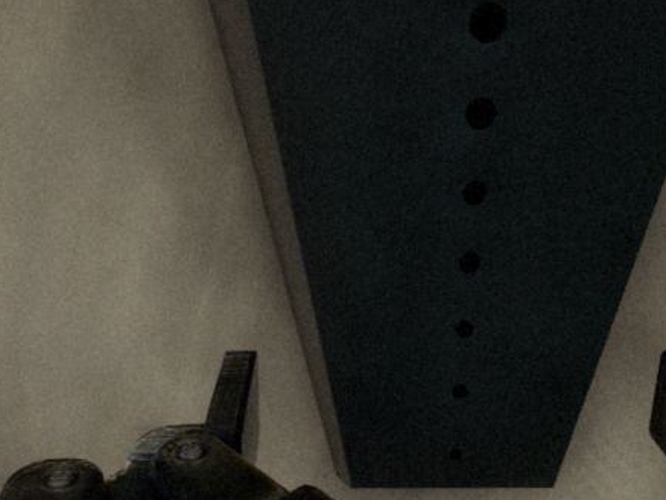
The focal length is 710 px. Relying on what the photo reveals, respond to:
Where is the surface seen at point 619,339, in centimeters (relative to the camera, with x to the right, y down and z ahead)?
(7.1, 2.2, 18.0)

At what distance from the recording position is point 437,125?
14.6 centimetres

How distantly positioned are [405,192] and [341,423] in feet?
0.183

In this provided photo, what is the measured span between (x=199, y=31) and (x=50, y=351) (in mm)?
86

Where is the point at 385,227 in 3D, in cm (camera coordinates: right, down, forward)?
(1.1, -0.5, 15.2)

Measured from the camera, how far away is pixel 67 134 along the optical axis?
169mm

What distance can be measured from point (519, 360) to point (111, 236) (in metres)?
0.100

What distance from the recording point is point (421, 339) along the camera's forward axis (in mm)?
160

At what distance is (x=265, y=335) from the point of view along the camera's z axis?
17.6 centimetres

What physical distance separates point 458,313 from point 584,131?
0.152 feet

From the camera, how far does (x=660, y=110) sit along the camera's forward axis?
0.484 ft

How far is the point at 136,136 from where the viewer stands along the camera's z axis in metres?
0.170

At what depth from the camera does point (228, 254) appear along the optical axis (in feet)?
0.571

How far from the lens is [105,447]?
0.582ft

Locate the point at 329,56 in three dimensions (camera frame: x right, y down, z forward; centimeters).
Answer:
(-0.1, -3.8, 14.1)

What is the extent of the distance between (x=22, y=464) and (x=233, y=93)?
10.7cm

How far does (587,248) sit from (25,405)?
139 mm

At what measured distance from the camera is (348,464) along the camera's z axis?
16.8 cm
